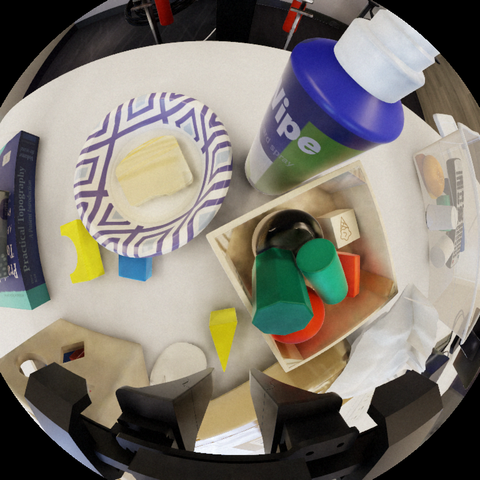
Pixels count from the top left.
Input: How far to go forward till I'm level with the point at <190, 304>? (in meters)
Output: 0.057 meters
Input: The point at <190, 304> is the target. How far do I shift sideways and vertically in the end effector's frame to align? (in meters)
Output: 0.044 meters to the left and 0.039 meters up
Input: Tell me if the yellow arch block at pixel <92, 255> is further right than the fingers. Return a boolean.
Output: false
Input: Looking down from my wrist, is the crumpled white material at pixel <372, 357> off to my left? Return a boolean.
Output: false
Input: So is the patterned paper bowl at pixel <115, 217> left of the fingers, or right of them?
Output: left
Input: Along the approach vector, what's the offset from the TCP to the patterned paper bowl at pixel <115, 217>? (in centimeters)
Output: 2.2 centimeters
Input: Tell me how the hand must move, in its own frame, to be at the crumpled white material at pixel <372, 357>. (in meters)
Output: 0.129 meters to the right, 0.011 meters down and 0.006 meters forward
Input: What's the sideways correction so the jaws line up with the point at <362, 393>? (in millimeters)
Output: 161 millimeters to the right
